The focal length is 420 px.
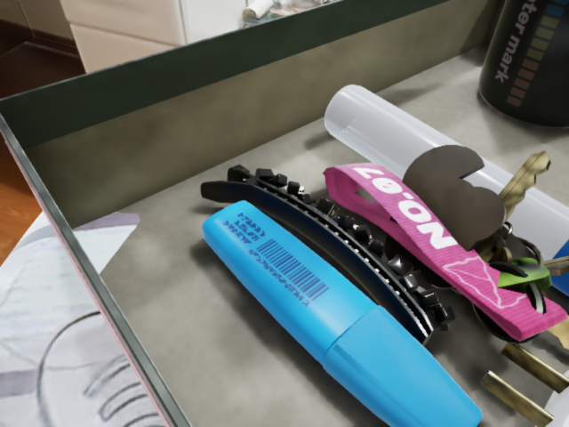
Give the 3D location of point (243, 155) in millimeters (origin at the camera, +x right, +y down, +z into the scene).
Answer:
(-19, -27, 198)

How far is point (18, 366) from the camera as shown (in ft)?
0.407

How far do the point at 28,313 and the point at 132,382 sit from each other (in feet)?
0.140

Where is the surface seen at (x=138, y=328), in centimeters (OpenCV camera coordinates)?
(-4.6, 3.7, 13.4)

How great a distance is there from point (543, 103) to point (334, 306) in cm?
16.1

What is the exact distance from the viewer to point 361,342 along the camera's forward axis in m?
0.116

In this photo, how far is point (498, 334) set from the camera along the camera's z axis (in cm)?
11.7

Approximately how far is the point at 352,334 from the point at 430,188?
0.217 ft

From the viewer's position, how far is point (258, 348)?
0.427 ft

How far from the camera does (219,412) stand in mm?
117

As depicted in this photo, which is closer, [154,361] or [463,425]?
[463,425]

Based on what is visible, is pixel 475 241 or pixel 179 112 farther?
pixel 179 112

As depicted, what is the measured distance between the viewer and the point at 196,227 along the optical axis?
165 millimetres

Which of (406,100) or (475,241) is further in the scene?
(406,100)

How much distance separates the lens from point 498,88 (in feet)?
0.719

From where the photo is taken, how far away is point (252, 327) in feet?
0.443
